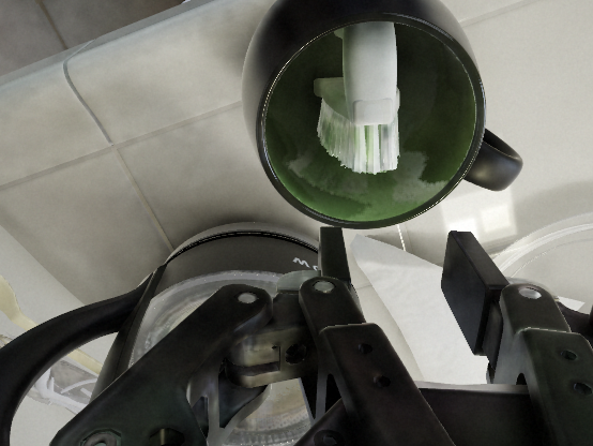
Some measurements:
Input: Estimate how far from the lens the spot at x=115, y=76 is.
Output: ~28.8 cm
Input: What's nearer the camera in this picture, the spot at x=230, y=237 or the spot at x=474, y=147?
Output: the spot at x=474, y=147
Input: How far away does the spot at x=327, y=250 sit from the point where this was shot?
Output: ~15.0 cm
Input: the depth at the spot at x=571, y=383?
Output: ~8.9 cm
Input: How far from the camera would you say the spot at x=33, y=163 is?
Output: ~32.2 cm
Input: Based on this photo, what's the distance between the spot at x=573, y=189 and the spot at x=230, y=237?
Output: ~21.9 cm
